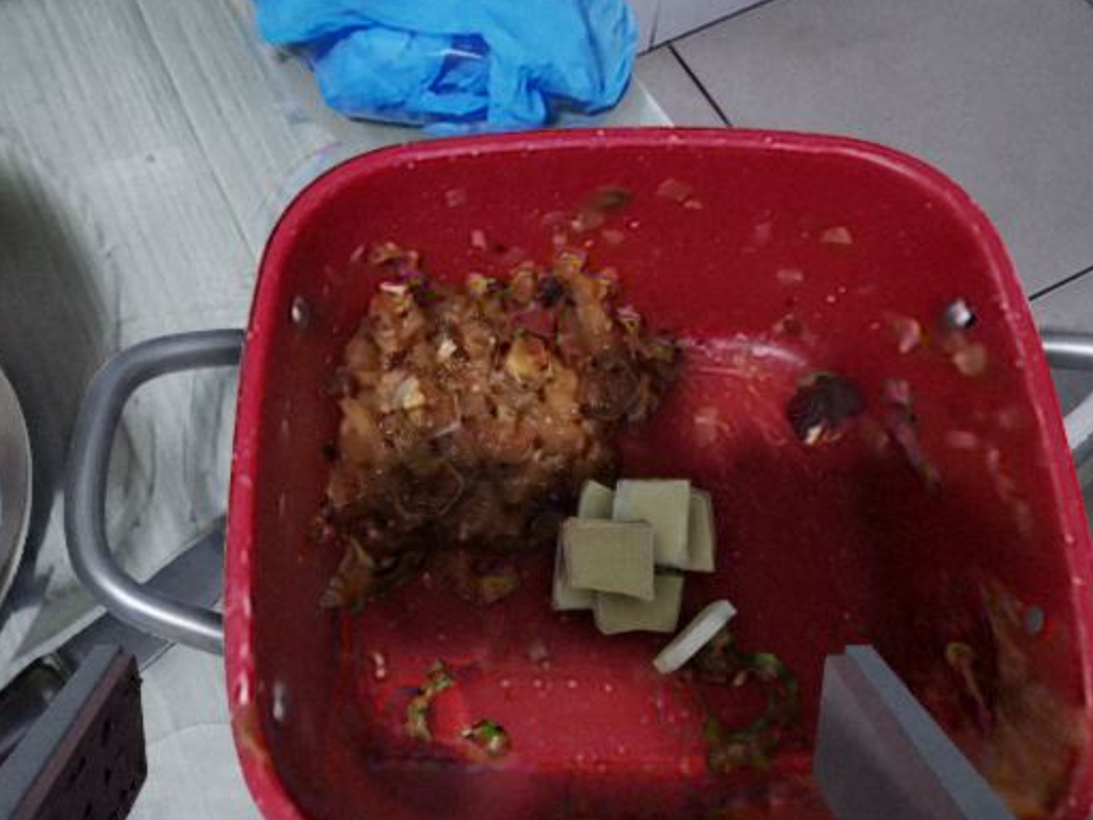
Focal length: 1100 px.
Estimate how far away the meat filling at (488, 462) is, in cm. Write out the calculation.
Real size ≈ 12.3 cm
Edge pixels: (472, 277), (500, 597)
Size in pixels = √((500 − 472)² + (597 − 277)²) = 321 px
Depth = focal length × real size / size in pixels = 1100 × 12.3 / 321 = 42.1 cm
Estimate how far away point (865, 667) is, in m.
0.14
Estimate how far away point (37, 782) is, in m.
0.12
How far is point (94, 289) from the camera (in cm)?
47.0
